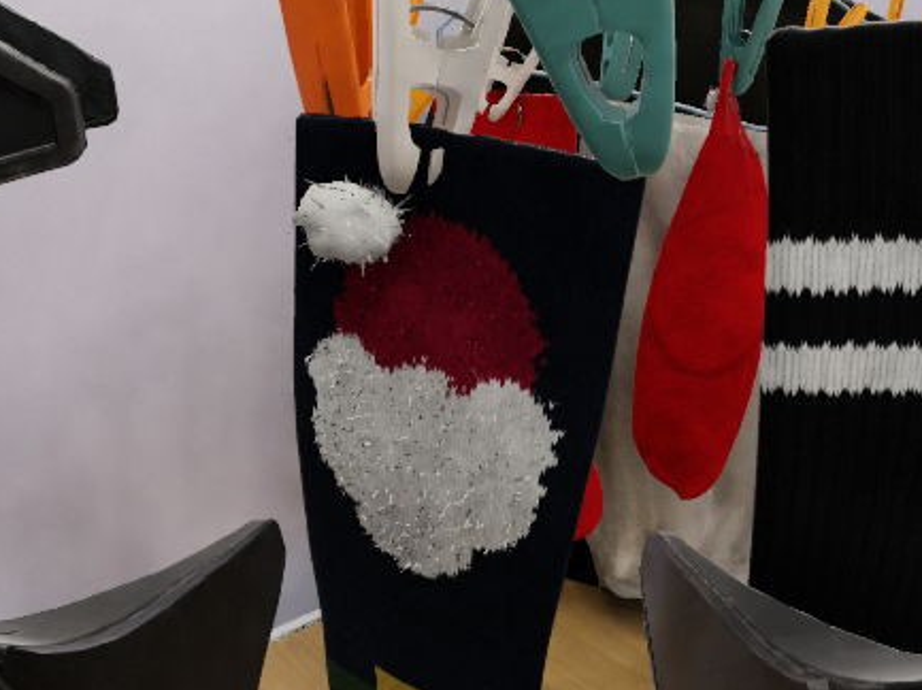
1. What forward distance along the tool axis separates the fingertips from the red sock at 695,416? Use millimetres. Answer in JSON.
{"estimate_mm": 198}
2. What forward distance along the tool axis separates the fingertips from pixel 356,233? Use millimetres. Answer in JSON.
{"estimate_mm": 22}
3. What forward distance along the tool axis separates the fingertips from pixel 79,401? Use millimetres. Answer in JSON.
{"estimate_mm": 199}
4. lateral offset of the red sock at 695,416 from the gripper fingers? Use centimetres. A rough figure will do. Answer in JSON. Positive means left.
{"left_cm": -11}
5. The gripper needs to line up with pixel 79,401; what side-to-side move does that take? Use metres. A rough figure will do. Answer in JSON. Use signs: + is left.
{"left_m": 0.25}
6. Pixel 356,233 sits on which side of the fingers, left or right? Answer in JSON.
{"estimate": "left"}
